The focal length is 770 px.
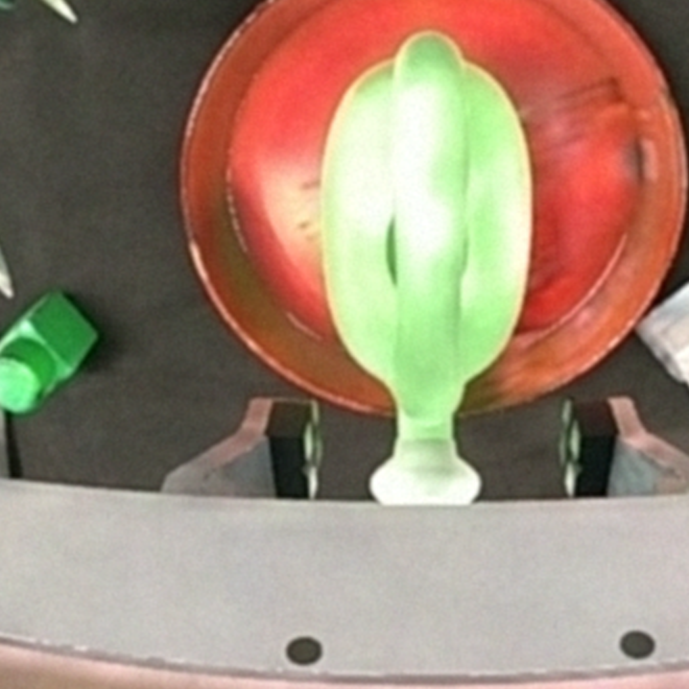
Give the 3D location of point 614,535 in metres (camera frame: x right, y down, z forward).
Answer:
(0.042, 0.031, 0.116)

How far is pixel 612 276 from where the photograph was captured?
0.315 metres

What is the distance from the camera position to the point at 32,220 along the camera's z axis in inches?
13.05

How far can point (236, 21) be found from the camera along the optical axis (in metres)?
0.282

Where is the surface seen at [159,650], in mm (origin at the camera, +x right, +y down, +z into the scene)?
(-26, 43, 102)

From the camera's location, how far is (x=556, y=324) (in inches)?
13.05

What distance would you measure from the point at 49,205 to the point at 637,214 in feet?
0.842

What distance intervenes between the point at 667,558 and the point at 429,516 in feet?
0.128

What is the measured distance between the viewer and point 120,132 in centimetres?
30.8

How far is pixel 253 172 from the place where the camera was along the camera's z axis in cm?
30.9

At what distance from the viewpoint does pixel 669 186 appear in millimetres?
282

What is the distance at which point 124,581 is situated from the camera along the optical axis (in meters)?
0.113
